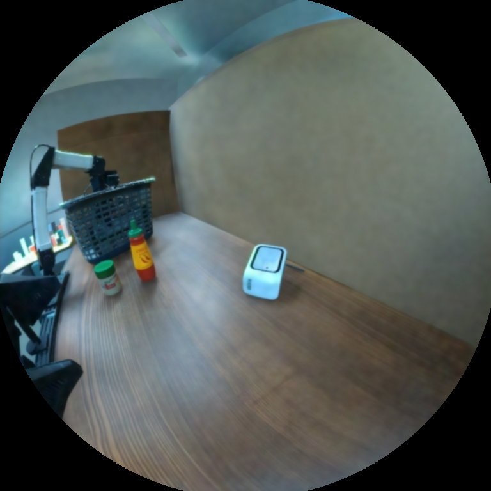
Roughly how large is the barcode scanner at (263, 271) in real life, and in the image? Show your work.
True span: about 13.6 cm
Opposite edges: (258, 296), (270, 245)
Span in pixels = sqrt((270 - 258)^2 + (296 - 245)^2) = 52 px
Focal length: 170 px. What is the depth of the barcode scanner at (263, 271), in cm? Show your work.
Distance = focal length * true span / span in pixels = 170 * 13.6 / 52 = 44.5 cm
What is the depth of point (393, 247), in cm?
30.2
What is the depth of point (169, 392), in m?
0.191
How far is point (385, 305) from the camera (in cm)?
33.7
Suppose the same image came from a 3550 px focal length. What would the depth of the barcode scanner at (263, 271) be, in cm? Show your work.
Distance = focal length * true span / span in pixels = 3550 * 13.6 / 52 = 928.5 cm
